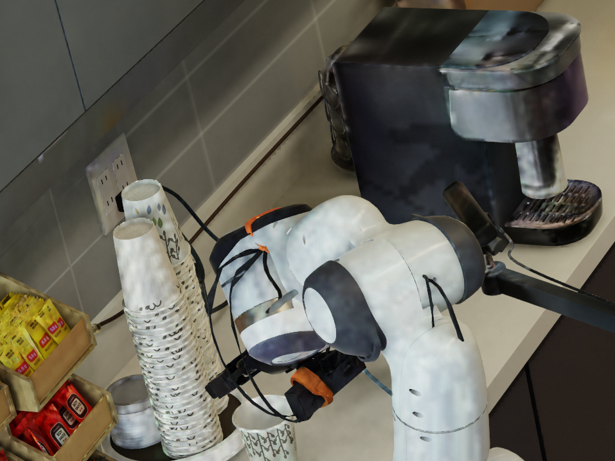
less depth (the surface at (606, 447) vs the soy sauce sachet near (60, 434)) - The soy sauce sachet near (60, 434).
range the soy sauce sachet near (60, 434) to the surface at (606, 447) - 1.06 m.
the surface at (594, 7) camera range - 4.99 m.
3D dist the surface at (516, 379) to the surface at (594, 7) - 1.09 m.
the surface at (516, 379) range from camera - 4.12 m.
